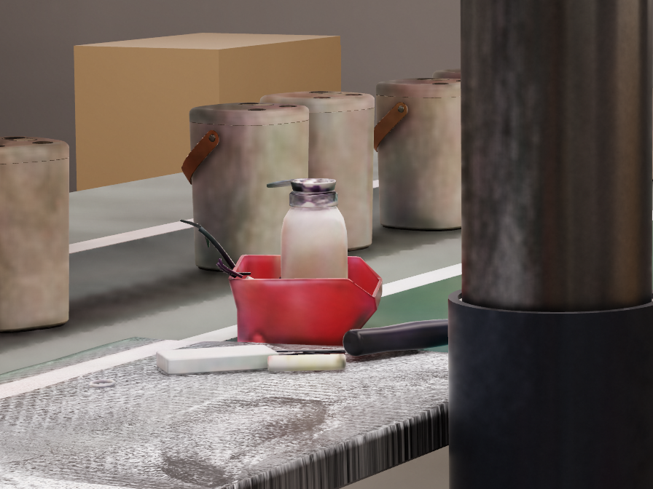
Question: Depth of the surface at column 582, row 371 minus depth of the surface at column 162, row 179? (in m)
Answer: -1.7 meters

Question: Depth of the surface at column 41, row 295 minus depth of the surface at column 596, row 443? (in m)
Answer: 0.6 meters

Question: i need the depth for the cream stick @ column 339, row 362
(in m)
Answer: 2.2 meters

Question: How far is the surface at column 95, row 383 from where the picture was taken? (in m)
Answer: 2.1 meters

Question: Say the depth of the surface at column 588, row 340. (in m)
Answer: 1.9 meters

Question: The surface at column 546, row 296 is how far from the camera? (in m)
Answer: 1.9 meters

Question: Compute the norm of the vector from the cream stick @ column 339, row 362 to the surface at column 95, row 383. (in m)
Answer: 0.2 meters

